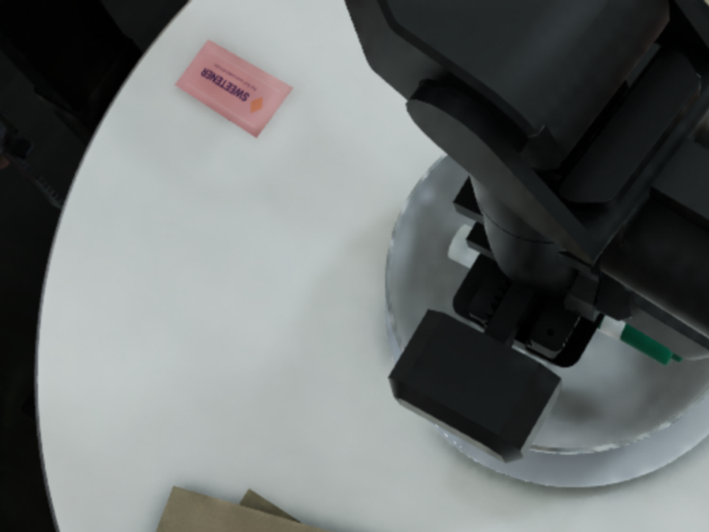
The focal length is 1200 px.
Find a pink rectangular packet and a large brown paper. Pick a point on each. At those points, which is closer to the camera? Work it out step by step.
Pink rectangular packet: at (251, 100), depth ~ 69.9 cm
Large brown paper: at (270, 508), depth ~ 63.4 cm
Depths: 63.4 < 69.9
Closer to the camera: large brown paper
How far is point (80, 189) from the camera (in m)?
0.71
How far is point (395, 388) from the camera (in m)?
0.49
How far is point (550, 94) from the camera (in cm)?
32.1
